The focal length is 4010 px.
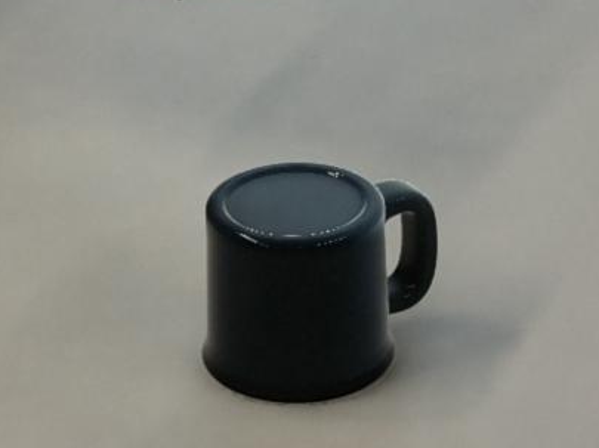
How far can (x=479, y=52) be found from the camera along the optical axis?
97.67 inches

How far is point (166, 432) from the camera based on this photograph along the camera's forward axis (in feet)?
6.868

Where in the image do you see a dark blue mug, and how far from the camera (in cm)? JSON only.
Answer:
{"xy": [312, 343], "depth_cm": 210.0}

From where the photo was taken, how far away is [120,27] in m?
2.527

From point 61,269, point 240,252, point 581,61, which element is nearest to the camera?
point 240,252

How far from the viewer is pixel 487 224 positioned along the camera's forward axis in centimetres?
228.5

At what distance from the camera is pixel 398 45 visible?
2.493 metres

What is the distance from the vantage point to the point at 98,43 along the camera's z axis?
2507mm

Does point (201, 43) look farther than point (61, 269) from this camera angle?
Yes

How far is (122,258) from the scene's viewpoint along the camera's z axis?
7.419ft

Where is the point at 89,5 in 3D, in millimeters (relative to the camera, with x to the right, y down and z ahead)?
(-134, -140, 2557)

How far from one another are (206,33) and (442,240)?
1.021 ft

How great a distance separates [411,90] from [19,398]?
41.5 cm

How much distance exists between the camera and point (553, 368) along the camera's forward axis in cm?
214.0

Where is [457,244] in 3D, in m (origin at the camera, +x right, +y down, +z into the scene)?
(0.089, 0.012, 2.264)

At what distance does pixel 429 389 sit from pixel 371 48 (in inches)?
16.38

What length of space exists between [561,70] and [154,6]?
0.898 ft

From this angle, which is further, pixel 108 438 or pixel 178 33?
pixel 178 33
